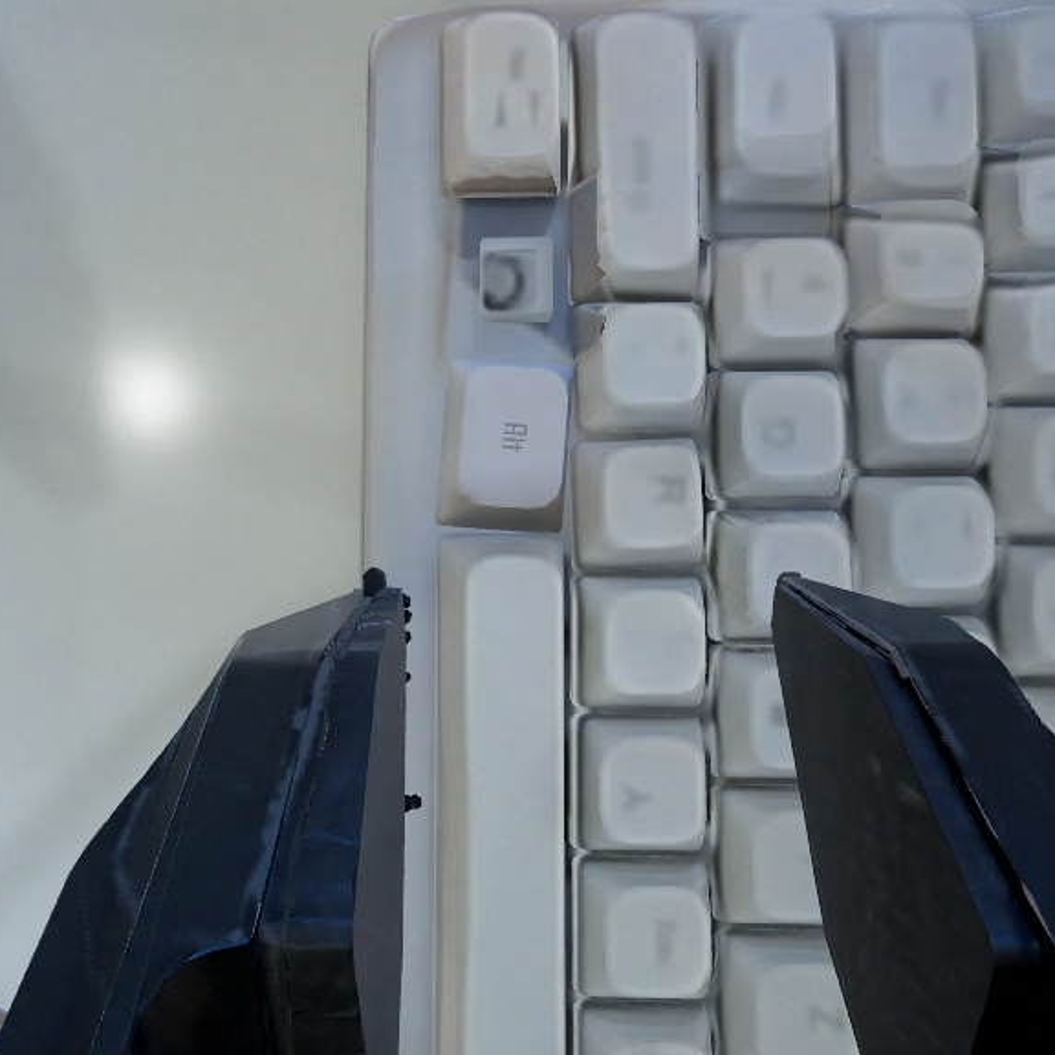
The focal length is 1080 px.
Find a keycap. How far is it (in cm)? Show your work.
Location: (522, 489)
Endpoints: (498, 529), (510, 362)
Size in pixels = √((510 - 498)² + (529 - 362)²) = 167 px
Physical size ≈ 2.2 cm
Depth = focal length · physical size / size in pixels = 1080 · 2.2 / 167 = 14.2 cm
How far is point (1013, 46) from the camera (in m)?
0.149
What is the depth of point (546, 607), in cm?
14.3
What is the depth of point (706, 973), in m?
0.137
